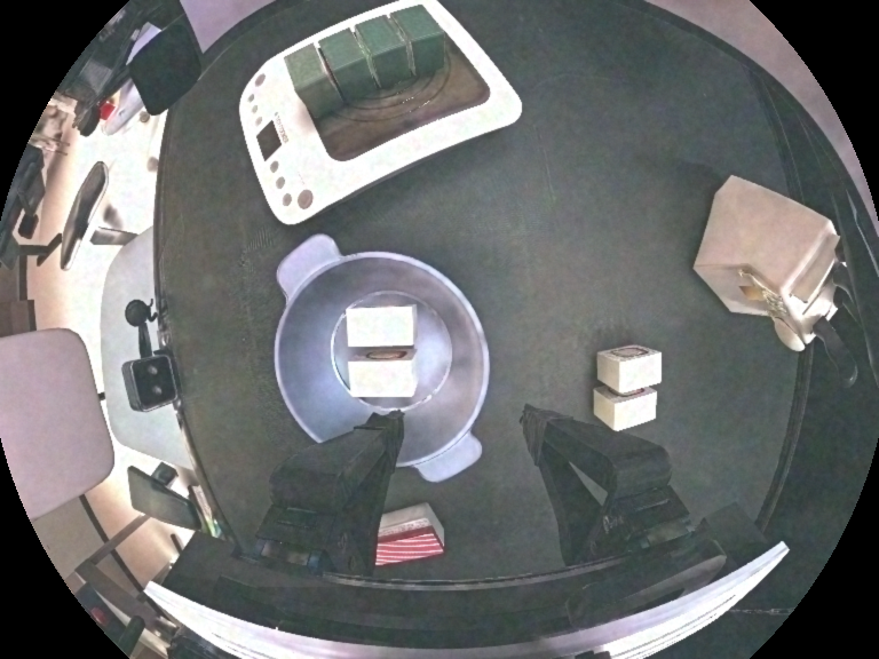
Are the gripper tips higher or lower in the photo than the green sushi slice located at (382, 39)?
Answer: In the photo, the gripper tips appear lower than the green sushi slice located at (382, 39).
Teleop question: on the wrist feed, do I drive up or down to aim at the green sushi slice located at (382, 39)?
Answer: Direction: up.
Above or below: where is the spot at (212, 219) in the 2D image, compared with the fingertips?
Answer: In the 2D image, the spot at (212, 219) is above the fingertips.
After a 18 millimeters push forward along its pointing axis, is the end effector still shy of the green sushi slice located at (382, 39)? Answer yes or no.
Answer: yes
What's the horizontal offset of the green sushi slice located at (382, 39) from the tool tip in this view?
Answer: I'd say 43 millimeters to the left.
